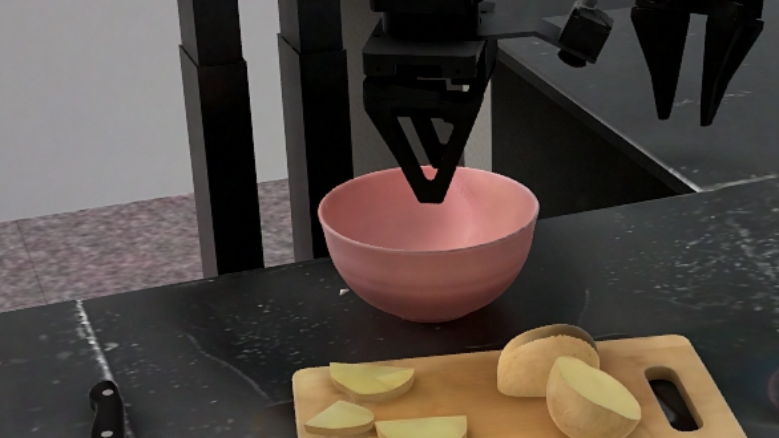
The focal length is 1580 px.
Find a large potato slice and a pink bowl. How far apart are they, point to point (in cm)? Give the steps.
Large potato slice: at (383, 384), depth ≈ 97.0 cm
Pink bowl: at (438, 286), depth ≈ 102.5 cm
Gap in the image plane ≈ 6.7 cm
Depth gap = 102.5 − 97.0 = 5.5 cm
Distance = √(gap in the image plane² + depth gap²) = √(6.7² + 5.5²) = 8.7 cm
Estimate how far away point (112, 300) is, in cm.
110.4
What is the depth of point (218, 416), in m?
0.965
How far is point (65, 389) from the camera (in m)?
0.992
